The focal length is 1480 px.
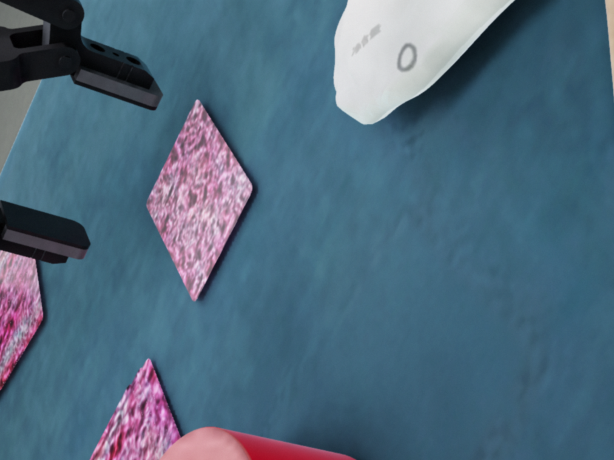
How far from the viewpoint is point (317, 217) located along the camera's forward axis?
21.45 inches

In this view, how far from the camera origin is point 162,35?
718 mm

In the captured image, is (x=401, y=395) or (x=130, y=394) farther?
(x=130, y=394)

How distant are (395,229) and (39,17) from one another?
0.538 ft

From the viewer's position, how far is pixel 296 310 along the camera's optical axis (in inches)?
21.29

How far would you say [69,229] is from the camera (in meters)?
0.622

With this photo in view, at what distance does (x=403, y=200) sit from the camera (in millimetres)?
498

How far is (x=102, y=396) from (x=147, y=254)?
2.66 inches

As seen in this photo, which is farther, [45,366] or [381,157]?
[45,366]

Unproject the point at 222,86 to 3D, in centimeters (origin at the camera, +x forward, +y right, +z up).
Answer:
(64.4, -3.7, 6.3)

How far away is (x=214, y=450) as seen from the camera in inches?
18.13

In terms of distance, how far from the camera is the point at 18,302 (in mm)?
788

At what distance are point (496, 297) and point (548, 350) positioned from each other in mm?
32

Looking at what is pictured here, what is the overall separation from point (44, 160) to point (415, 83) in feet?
1.286

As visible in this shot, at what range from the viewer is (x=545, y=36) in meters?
0.454

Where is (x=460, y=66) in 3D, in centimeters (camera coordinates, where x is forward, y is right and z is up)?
(49.0, 5.1, 5.4)

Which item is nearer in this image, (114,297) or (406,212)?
(406,212)
